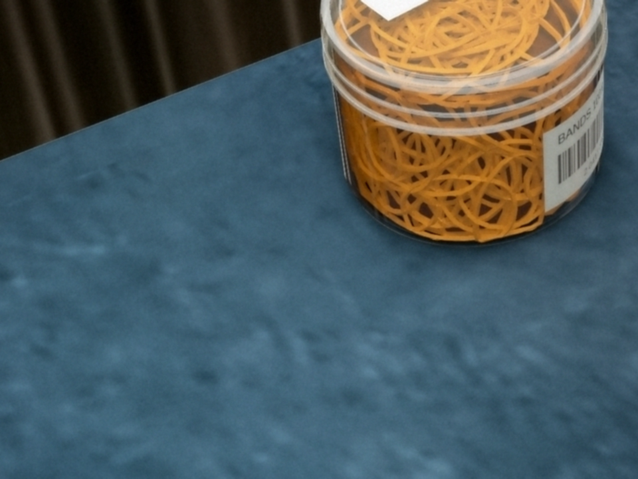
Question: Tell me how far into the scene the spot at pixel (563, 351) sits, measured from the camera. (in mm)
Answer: 499

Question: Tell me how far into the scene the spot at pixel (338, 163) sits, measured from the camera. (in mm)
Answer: 563

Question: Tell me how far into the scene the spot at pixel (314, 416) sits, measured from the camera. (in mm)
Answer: 492

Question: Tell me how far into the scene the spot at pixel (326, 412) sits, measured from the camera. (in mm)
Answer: 493

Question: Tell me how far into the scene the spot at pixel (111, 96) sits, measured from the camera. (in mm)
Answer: 950

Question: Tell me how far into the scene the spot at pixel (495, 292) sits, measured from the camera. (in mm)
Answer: 517

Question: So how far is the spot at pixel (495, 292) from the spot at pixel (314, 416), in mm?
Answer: 68

